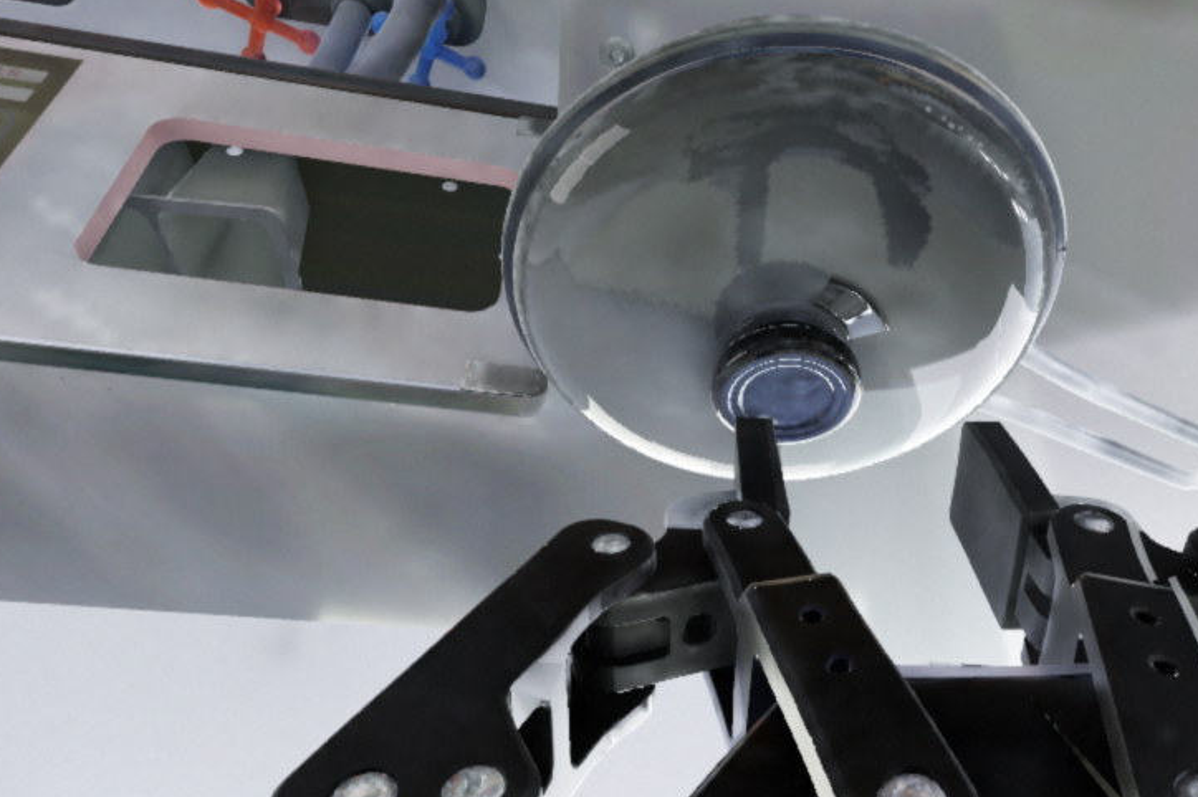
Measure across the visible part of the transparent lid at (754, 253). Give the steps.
Actual span ~ 11.3 cm
Edge pixels: (503, 253), (1063, 253)
Apparent span = 1063 - 503 = 560 px
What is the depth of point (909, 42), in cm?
15.9
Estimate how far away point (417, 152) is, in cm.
34.3
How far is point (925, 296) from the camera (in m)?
0.183
